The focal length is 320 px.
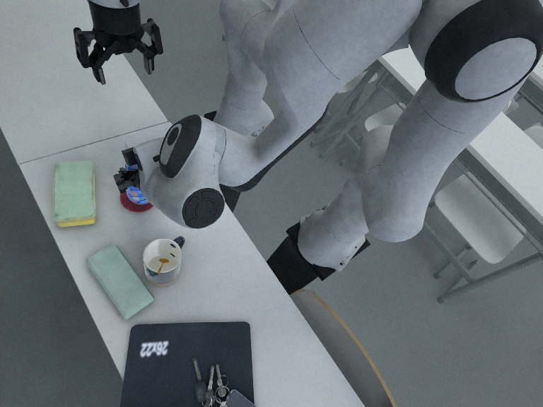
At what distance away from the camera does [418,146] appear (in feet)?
1.580

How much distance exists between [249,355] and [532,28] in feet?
2.359

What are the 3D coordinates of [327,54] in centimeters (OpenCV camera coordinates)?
(5.9, -15.8, 33.3)

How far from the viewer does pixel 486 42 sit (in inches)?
10.83

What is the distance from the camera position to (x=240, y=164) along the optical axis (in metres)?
0.534

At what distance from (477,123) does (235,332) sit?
0.624 m

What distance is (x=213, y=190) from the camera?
0.477m

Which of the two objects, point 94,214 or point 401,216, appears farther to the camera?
point 94,214

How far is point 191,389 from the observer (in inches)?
25.42

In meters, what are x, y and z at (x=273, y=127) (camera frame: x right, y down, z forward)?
(0.004, -0.124, 0.515)

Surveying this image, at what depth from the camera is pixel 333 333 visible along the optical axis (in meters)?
0.803

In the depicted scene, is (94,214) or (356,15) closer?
(356,15)

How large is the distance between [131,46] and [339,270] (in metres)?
0.712

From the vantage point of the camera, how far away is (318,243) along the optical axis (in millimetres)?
811

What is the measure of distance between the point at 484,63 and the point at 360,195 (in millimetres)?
422

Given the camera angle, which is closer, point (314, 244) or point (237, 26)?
point (237, 26)

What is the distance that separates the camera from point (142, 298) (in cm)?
67.9

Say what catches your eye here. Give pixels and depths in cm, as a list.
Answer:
- dark blue mug (161,246): 71.7 cm
- green sponge (131,297): 67.3 cm
